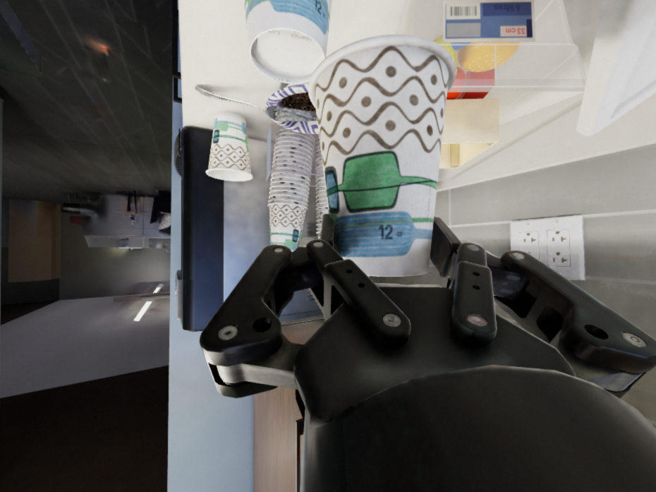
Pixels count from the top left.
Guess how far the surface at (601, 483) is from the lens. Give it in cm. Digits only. 3.0
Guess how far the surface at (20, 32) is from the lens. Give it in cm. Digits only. 34.3
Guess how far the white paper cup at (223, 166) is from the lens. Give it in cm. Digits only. 48.3
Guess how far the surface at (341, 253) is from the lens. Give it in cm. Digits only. 15.0
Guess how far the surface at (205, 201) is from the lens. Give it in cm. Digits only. 56.4
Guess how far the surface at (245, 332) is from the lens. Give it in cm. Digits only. 7.8
